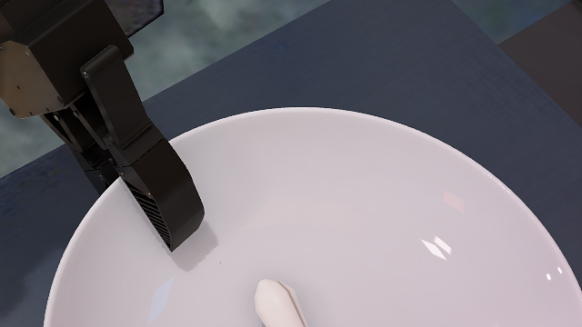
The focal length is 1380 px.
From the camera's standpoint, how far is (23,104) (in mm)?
780

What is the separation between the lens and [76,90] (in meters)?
0.743

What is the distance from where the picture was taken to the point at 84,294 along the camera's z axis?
2.527 ft

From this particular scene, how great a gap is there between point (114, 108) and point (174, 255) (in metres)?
0.108

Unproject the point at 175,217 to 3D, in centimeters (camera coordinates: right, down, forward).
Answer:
(-6.6, 3.1, 78.4)

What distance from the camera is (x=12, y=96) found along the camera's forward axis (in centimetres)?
78.5

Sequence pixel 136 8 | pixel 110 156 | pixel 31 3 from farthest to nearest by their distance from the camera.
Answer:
pixel 136 8 → pixel 110 156 → pixel 31 3

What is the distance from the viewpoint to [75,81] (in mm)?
743

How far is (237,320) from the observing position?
80.7 cm

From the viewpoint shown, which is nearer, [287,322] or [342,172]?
[287,322]

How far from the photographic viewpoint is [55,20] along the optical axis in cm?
73.9

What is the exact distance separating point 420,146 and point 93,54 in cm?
21.4

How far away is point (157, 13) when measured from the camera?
2.042 metres

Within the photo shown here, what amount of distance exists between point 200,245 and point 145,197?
0.056 m

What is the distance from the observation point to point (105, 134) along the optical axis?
0.770 meters

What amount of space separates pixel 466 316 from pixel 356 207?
0.095m

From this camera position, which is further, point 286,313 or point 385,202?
point 385,202

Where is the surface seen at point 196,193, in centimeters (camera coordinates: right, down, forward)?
(-5.4, 1.7, 79.1)

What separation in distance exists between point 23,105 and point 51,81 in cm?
5.5

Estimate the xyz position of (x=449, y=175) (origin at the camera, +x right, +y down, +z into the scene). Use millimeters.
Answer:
(97, 7, 840)

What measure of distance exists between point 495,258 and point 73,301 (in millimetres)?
254

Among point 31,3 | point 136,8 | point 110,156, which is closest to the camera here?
point 31,3
